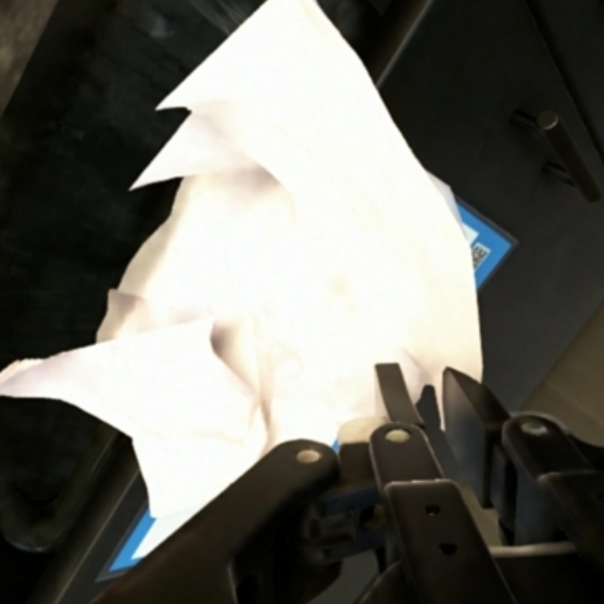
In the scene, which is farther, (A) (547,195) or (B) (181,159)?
(A) (547,195)

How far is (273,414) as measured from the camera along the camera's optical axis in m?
0.209

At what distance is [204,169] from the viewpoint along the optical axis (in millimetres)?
204

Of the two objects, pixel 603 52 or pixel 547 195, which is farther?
pixel 547 195

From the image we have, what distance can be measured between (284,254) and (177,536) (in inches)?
5.24

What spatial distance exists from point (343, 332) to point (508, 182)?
265mm

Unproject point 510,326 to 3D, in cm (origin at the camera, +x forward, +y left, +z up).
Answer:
(60.4, -20.2, -2.4)

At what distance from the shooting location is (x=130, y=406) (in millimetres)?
216

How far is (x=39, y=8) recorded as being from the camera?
14.9cm

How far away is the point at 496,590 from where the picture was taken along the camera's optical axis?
0.261 ft

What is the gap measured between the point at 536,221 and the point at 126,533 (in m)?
0.371

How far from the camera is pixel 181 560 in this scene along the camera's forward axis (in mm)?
93

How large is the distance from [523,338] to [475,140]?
36.2cm

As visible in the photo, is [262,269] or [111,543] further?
[111,543]

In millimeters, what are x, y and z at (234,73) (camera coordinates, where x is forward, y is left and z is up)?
(170, 19, 63)

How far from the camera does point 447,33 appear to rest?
28.1cm

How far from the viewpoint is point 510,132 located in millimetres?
376

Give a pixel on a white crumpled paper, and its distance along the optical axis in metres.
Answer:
[289,188], 0.202 metres
